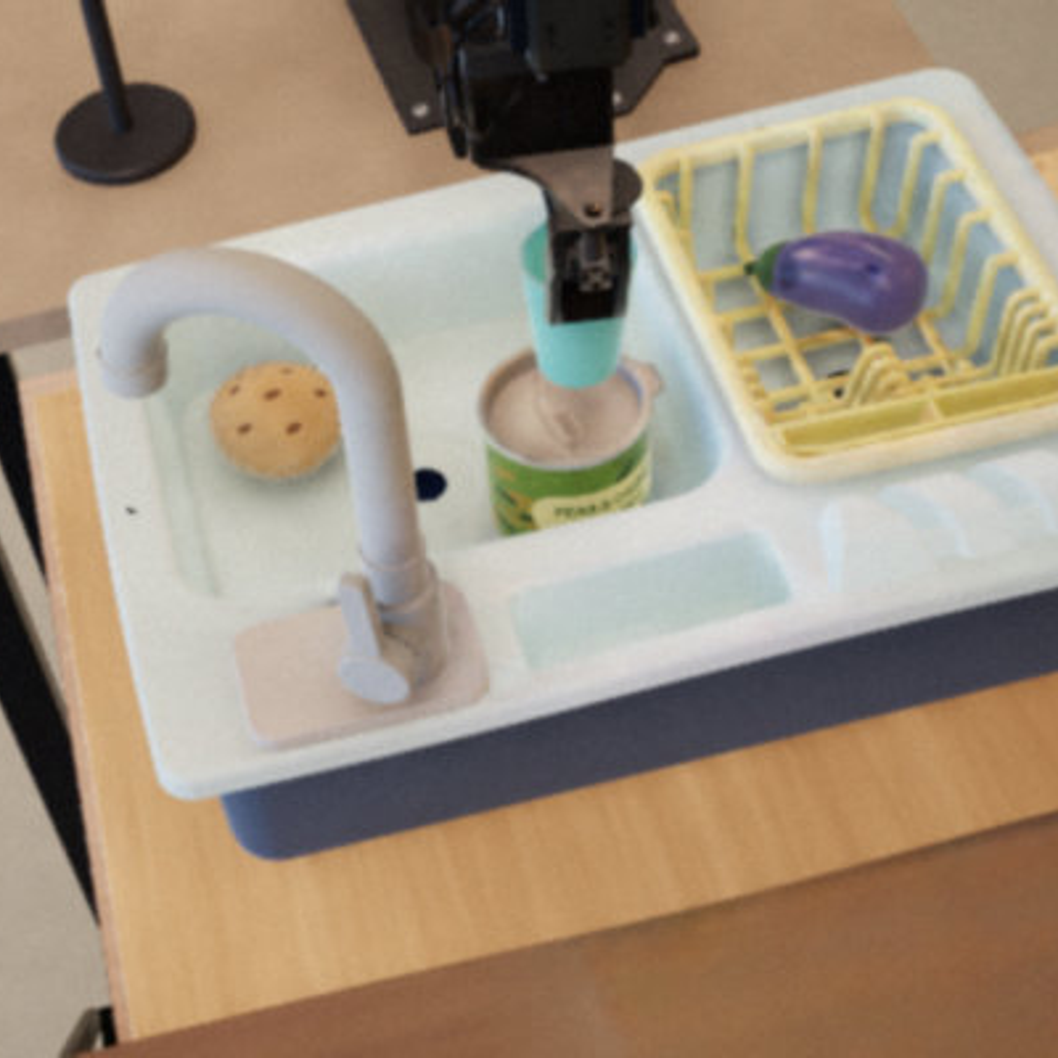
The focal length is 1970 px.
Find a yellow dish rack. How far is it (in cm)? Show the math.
Location: (935, 427)
Endpoints: (693, 327), (1036, 251)
Size in pixels = sqrt((1036 - 693)^2 + (327 - 251)^2) = 351 px
Actual size: about 13.3 cm
Distance from the camera = focal length * actual size / size in pixels = 1970 * 13.3 / 351 = 74.6 cm
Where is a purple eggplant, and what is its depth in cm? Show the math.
Location: (800, 268)
Endpoints: (772, 244), (925, 303)
Size in pixels = sqrt((925 - 772)^2 + (303 - 244)^2) = 164 px
Actual size: about 6.6 cm
Distance from the camera = focal length * actual size / size in pixels = 1970 * 6.6 / 164 = 79.3 cm
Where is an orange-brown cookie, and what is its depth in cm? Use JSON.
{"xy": [263, 413], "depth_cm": 80.1}
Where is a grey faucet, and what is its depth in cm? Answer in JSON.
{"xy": [390, 620], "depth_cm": 63.7}
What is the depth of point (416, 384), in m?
0.842
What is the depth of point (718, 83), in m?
1.003
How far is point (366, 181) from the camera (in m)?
0.996
